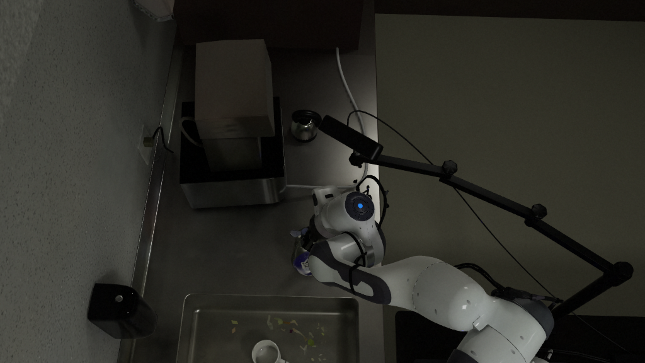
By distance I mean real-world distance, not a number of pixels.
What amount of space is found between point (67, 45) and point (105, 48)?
0.715 ft

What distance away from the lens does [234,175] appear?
1728mm

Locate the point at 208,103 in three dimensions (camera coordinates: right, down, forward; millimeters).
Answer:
(-299, -205, 1492)

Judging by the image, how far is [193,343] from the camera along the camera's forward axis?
1.839m

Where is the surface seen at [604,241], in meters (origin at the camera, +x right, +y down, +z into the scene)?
(1.382, 0.292, 2.796)

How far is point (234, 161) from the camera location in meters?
1.679

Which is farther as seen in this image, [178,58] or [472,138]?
[472,138]

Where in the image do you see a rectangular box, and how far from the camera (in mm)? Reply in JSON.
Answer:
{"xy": [224, 132], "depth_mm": 1529}

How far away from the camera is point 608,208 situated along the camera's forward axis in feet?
9.439

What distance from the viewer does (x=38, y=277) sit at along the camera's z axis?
3.597ft

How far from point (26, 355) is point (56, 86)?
0.523 meters

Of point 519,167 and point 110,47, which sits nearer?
point 110,47

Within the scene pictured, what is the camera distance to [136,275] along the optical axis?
1695 millimetres

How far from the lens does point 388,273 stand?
1.107m

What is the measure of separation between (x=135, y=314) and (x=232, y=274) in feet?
1.466

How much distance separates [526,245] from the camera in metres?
2.776

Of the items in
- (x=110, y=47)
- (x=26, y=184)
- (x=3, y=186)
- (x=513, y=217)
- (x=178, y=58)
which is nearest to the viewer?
(x=3, y=186)

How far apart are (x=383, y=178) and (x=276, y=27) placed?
1107mm
